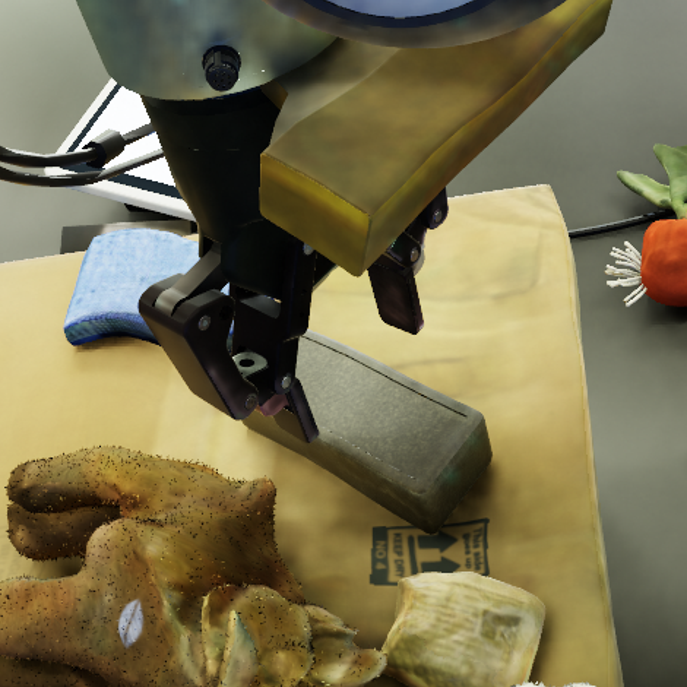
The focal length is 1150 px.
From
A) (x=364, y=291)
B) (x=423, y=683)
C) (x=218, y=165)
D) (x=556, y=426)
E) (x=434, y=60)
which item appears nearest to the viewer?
(x=434, y=60)

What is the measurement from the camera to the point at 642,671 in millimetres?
705

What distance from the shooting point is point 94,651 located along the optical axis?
429 mm

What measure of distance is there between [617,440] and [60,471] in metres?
0.468

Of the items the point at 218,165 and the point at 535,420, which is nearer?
the point at 218,165

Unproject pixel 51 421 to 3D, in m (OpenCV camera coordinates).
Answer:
(-0.149, 0.040, 0.586)

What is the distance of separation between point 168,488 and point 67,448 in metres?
0.125

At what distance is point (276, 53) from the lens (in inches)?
13.50

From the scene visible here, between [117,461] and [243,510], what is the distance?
0.190 ft

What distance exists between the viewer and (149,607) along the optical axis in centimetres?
41.1

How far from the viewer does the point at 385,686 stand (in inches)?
17.64

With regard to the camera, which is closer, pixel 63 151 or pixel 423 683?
pixel 423 683

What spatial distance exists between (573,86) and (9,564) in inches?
31.65

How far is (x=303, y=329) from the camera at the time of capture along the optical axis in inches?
17.03

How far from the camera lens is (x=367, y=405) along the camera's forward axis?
504mm

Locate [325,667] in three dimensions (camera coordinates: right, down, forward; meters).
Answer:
(-0.007, 0.122, 0.430)

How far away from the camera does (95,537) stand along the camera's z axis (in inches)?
17.62
